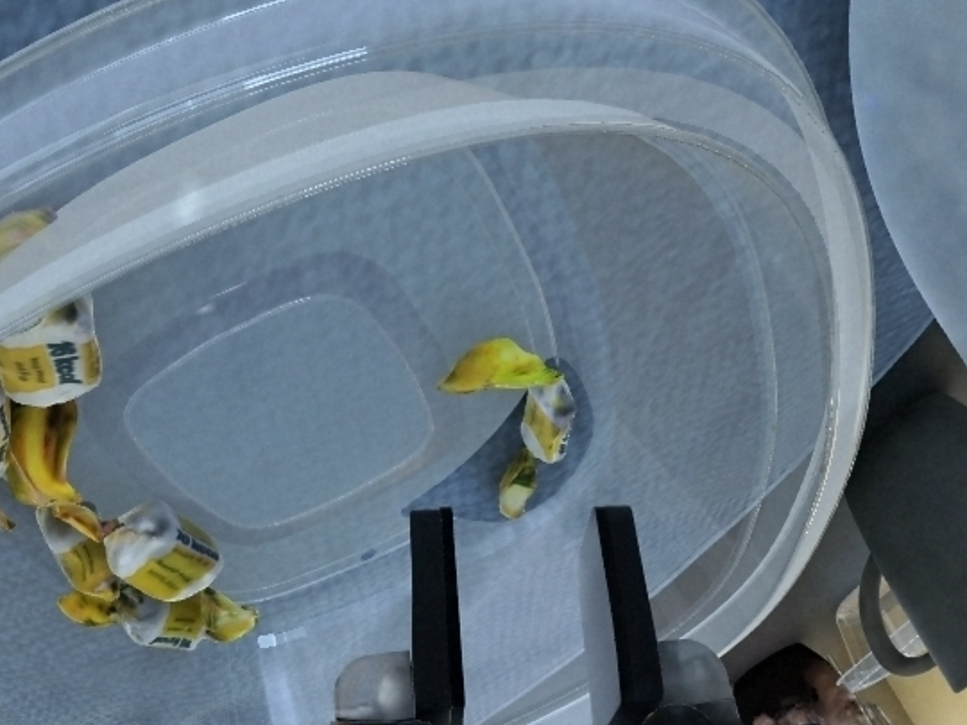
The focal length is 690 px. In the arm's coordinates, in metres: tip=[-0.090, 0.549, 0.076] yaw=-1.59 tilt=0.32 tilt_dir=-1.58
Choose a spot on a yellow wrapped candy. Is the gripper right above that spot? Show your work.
Yellow wrapped candy: pixel (468, 373)
Going straight down, the gripper lands at: (456, 405)
Offset right in the image ≈ 0.001 m
Offset up in the image ≈ 0.013 m
Image right, in the arm's axes = (cos(yaw), sin(yaw)) = (cos(-1.59), sin(-1.59)) = (-0.019, -1.000)
Image up, in the arm's axes = (-sin(yaw), cos(yaw)) = (1.000, -0.019)
Move = offset right · image right + offset up · image up = 0.001 · (-0.019, -1.000) + 0.013 · (1.000, -0.019) = (0.013, -0.001) m
Target = tip + move = (-0.090, 0.549) + (0.013, -0.001) = (-0.077, 0.548) m
Length of the move = √(0.013² + (-0.001)²) = 0.013 m
Lined up (within 0.02 m)? 0.013 < 0.02, so yes
